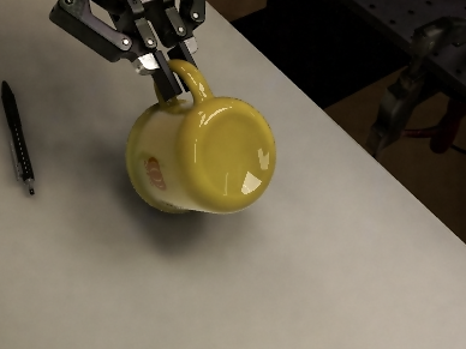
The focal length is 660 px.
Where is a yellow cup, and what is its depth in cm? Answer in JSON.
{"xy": [178, 150], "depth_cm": 46.8}
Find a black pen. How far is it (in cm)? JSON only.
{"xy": [21, 168], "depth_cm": 56.0}
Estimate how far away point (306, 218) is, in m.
0.573
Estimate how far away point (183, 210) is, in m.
0.554
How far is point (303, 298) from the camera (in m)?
0.524
